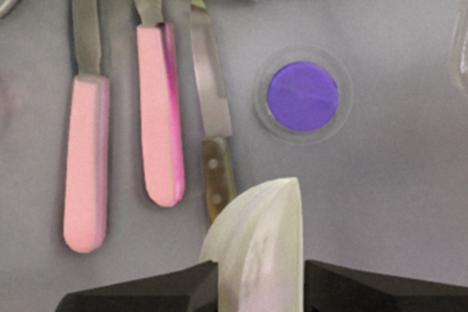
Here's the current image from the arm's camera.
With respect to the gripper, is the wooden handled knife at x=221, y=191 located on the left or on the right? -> The answer is left.
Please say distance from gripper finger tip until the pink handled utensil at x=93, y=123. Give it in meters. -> Something like 0.229 meters.
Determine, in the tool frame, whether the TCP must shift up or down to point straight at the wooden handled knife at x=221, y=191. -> Move the gripper down.
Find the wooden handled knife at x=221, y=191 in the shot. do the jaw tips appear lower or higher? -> In the shot, the jaw tips appear lower than the wooden handled knife at x=221, y=191.
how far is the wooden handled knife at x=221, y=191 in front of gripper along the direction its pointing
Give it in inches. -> Roughly 7.8 inches ahead of the tips.
